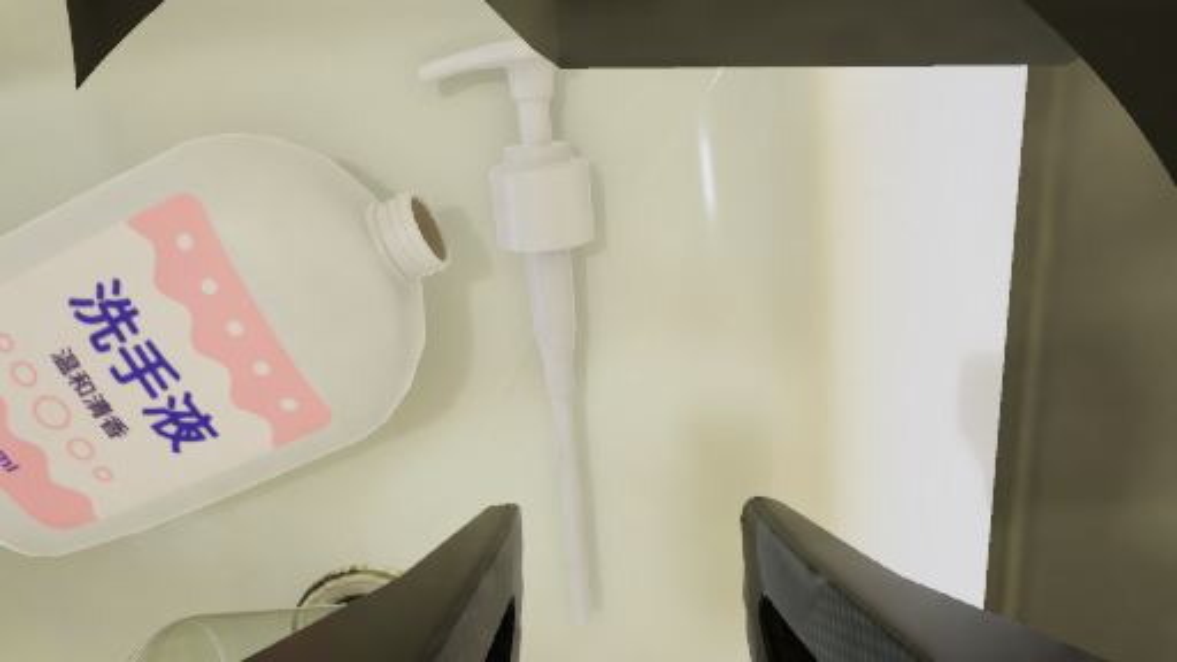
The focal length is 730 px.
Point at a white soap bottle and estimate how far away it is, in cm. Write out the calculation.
Position in the image: (214, 385)
Opposite edges: (130, 170), (261, 481)
Span in the image = √((261 - 130)² + (481 - 170)²) = 337 px
Actual span ≈ 9.0 cm
Depth = focal length · actual span / span in the image = 730 · 9.0 / 337 = 19.5 cm
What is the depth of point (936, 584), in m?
0.139
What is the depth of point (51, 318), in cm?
18.5
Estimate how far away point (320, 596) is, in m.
0.277
